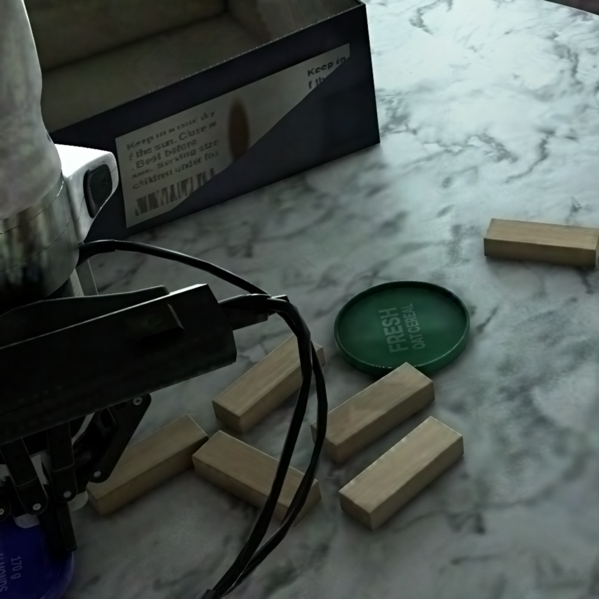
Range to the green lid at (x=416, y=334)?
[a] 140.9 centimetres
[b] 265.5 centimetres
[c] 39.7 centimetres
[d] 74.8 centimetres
d
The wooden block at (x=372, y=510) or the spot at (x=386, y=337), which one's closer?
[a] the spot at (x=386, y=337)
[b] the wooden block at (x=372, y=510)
b
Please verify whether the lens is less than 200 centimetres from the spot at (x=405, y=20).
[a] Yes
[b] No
a
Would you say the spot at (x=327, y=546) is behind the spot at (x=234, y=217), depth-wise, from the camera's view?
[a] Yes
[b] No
b
